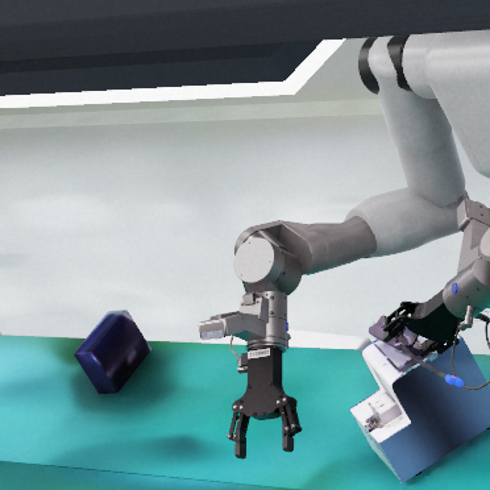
Estimate the distance from the camera to the small dark box near [121, 345].
A: 2.0 meters
B: 0.9 meters
C: 4.3 meters
=> C
Tell me how far into the scene the dark purple clamp near [411, 347] sits, measured from the camera.
A: 1.9 meters
B: 3.5 meters
=> B
In the real world, how wide is the small dark box near [121, 345]?
A: 0.2 meters
B: 0.4 meters
C: 0.1 meters
=> C
